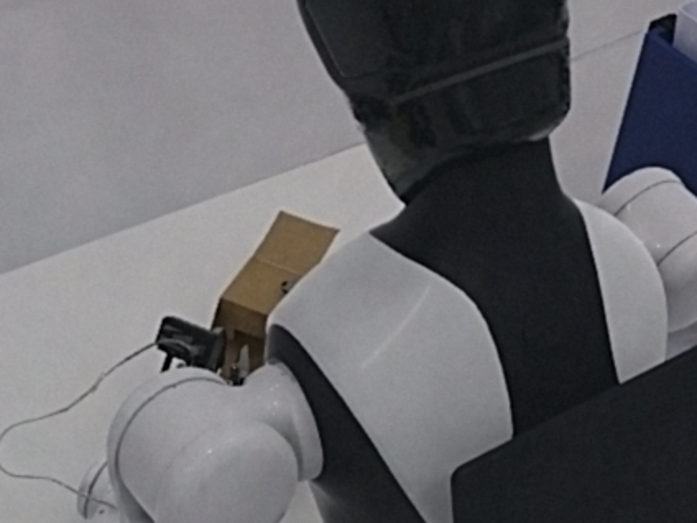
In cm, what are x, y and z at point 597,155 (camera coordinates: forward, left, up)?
(336.7, -60.7, 25.7)

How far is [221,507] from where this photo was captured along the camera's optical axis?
3.236ft

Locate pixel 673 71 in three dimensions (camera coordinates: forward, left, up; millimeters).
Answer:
(2211, -517, 301)

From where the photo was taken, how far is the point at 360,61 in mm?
975

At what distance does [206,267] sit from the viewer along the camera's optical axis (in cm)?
194.2

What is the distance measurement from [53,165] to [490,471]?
2402 millimetres

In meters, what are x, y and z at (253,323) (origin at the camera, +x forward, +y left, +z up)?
(1.610, 0.112, -0.073)

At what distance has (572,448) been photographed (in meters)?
0.997

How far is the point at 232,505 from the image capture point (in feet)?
3.254

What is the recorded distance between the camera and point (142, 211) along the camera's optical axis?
309.8cm

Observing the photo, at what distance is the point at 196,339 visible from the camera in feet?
4.732

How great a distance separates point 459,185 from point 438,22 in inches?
4.89

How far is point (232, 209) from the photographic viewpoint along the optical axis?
2.037m

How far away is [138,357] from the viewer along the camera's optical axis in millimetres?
1806
